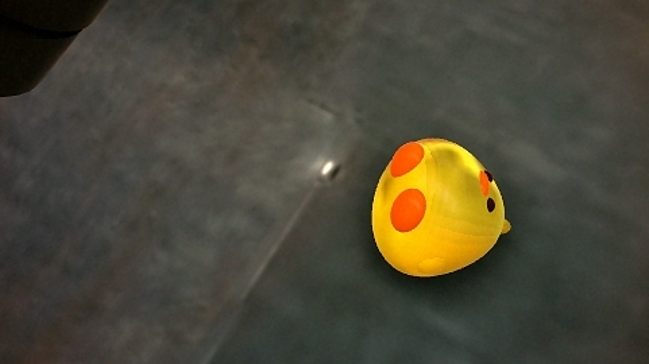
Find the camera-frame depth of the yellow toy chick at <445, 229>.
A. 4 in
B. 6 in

B. 6 in

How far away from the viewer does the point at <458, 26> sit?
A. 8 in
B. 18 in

A. 8 in

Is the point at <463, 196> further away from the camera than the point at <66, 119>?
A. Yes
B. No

B. No

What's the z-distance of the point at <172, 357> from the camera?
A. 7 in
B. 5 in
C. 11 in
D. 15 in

A. 7 in

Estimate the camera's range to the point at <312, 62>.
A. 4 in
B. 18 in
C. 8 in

C. 8 in

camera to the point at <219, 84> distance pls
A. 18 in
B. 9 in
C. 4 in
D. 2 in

B. 9 in

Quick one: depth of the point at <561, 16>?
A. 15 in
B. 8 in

B. 8 in

